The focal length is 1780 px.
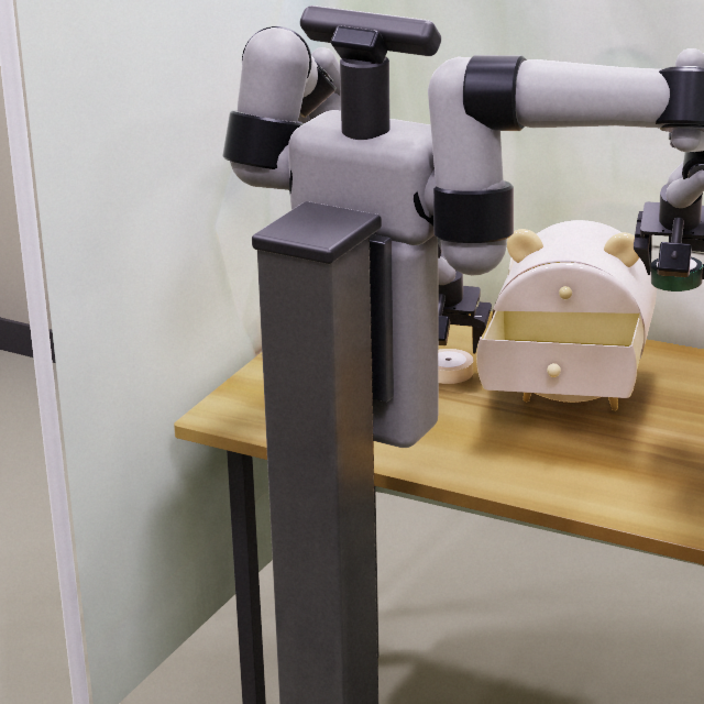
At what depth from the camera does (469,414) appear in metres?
2.70

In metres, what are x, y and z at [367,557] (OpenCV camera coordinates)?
(0.021, 0.267, 2.316)

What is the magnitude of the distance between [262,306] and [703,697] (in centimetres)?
152.5

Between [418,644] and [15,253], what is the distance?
1658 millimetres

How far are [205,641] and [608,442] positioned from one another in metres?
1.17

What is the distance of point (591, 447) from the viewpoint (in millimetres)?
2596

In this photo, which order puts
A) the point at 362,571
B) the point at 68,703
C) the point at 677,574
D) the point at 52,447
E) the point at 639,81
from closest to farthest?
the point at 639,81 → the point at 362,571 → the point at 52,447 → the point at 68,703 → the point at 677,574

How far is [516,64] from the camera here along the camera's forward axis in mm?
2055

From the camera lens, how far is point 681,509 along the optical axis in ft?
7.99

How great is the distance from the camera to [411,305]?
220.9 centimetres

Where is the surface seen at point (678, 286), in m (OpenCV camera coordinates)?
(0.454, -0.091, 2.481)

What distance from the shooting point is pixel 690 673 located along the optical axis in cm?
333.7

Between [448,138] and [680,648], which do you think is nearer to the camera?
[448,138]

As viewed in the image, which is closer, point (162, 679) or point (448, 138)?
point (448, 138)

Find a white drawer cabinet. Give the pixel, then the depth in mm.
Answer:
(572, 338), 2695 mm

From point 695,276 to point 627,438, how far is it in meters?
0.28

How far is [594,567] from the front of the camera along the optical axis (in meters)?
3.67

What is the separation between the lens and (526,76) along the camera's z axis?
2047 mm
